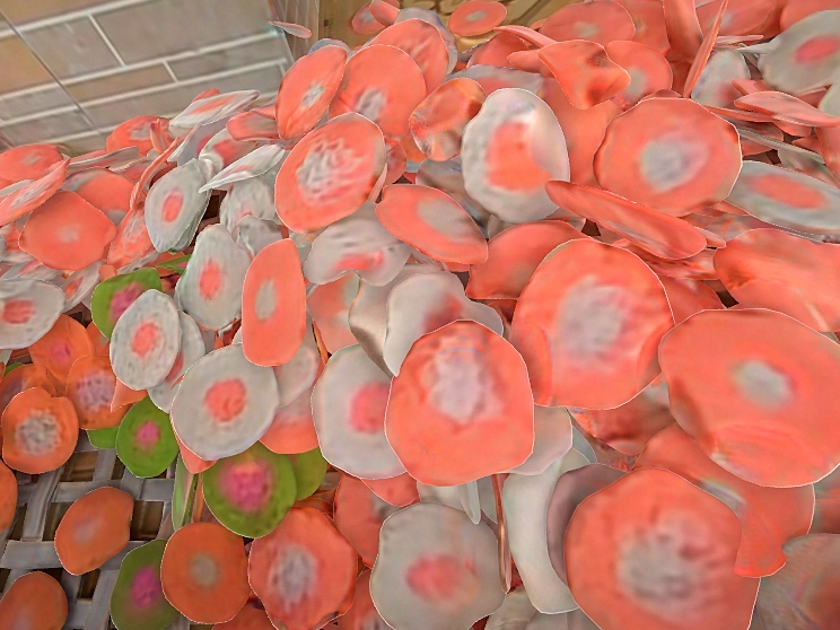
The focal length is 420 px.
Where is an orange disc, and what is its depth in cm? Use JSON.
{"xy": [313, 559], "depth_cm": 23.9}
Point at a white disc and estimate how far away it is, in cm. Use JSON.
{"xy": [11, 299], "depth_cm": 33.4}
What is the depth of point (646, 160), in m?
0.233
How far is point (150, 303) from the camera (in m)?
0.289
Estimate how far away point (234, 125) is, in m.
0.329
